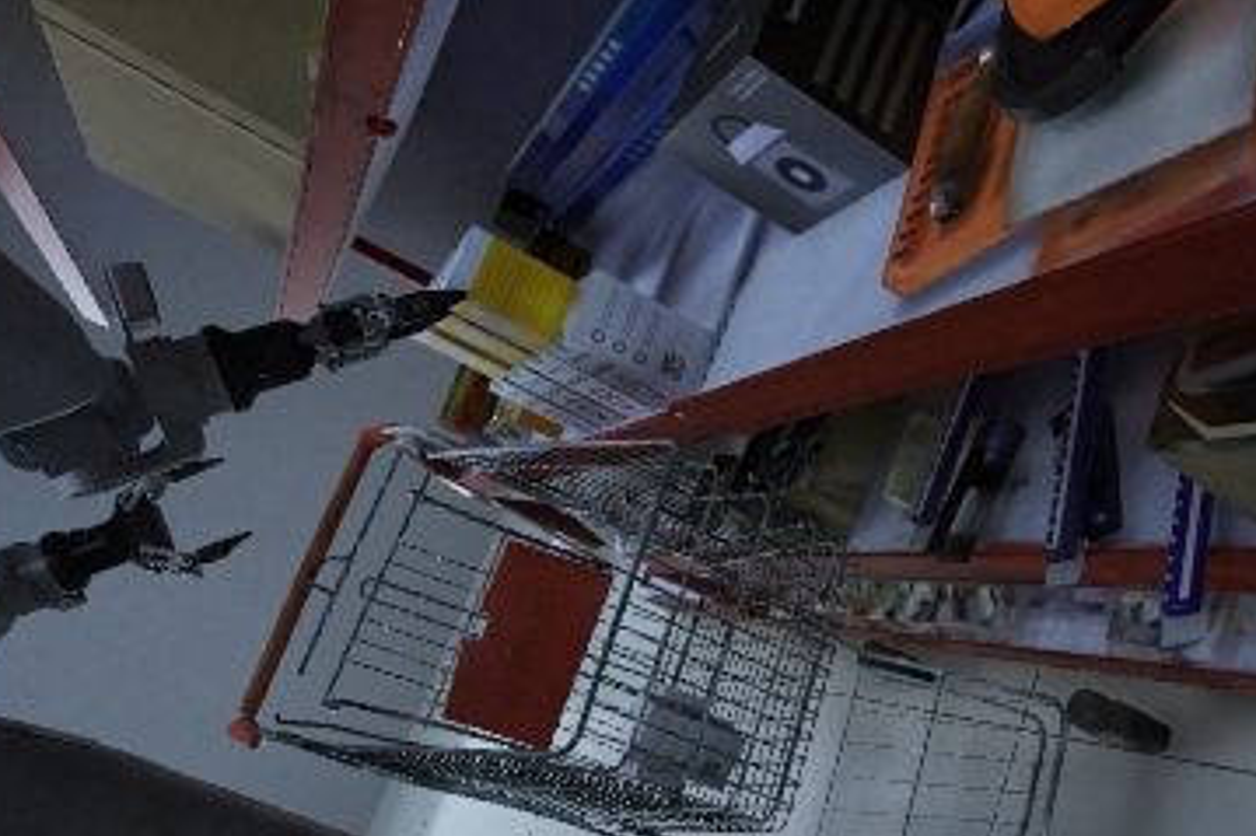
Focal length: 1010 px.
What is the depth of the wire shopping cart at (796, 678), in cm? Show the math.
Actual size: about 100.6 cm
Edges: (305, 552), (1066, 748)
Apparent size = sqrt((1066 - 305)^2 + (748 - 552)^2) = 786 px
Distance = focal length * actual size / apparent size = 1010 * 100.6 / 786 = 129.3 cm
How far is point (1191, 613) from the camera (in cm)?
71.6
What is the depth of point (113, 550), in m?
1.08
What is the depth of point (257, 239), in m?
1.27
